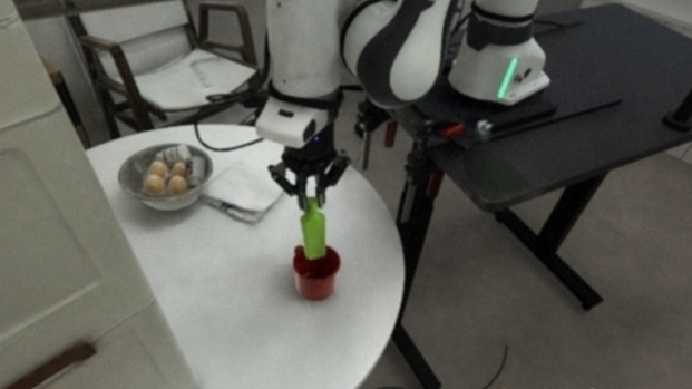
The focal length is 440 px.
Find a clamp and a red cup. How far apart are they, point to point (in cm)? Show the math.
Clamp: pixel (422, 166), depth ~ 89.6 cm
Red cup: pixel (323, 270), depth ~ 90.3 cm
Offset in the image plane ~ 29.5 cm
Depth offset = 90.3 - 89.6 = 0.7 cm
Straight-line distance = sqrt(offset in the image plane**2 + depth offset**2) = sqrt(29.5**2 + 0.7**2) = 29.5 cm
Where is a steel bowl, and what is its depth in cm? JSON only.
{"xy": [133, 183], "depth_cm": 98.1}
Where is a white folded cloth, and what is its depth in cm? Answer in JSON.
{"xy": [242, 191], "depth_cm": 101.8}
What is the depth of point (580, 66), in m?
1.114
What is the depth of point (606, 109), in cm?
98.3
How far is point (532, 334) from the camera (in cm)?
170.3
